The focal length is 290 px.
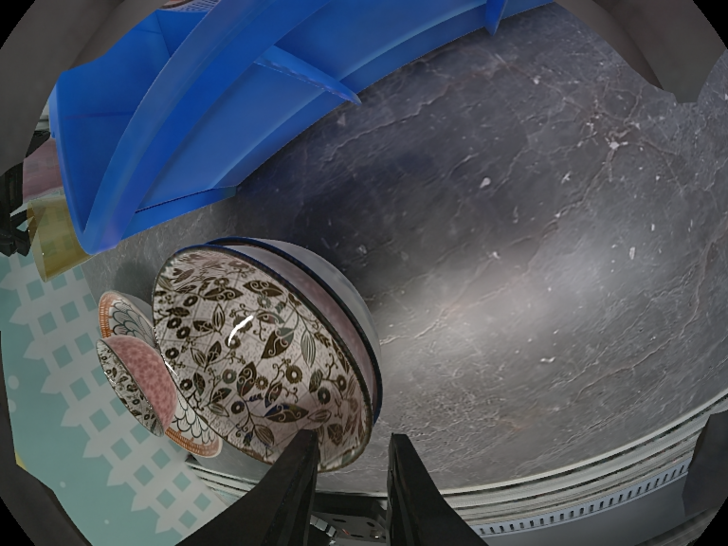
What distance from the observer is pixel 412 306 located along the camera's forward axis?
0.15 meters

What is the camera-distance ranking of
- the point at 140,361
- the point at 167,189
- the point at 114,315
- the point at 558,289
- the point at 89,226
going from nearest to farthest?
1. the point at 89,226
2. the point at 167,189
3. the point at 558,289
4. the point at 140,361
5. the point at 114,315

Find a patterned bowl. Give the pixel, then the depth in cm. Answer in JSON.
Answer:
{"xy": [154, 400], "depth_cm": 19.5}

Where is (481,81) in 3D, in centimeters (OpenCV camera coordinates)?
(5.4, -8.8, 10.8)

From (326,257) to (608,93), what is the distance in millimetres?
174

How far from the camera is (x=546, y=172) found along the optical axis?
112 millimetres

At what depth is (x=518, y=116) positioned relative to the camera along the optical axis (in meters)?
0.11

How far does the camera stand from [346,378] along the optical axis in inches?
5.47

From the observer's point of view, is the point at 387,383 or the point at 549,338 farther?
the point at 387,383

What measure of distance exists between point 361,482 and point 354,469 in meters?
0.02

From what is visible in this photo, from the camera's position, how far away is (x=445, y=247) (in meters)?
0.14

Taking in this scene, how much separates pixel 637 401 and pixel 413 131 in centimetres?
22.3

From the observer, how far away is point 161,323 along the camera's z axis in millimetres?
122

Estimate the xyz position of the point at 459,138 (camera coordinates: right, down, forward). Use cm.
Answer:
(4.4, -6.2, 12.1)

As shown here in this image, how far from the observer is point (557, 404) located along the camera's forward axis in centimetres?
14.5

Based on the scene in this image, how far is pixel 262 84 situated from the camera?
0.259ft

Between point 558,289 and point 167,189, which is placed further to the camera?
point 558,289

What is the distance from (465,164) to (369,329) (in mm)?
85
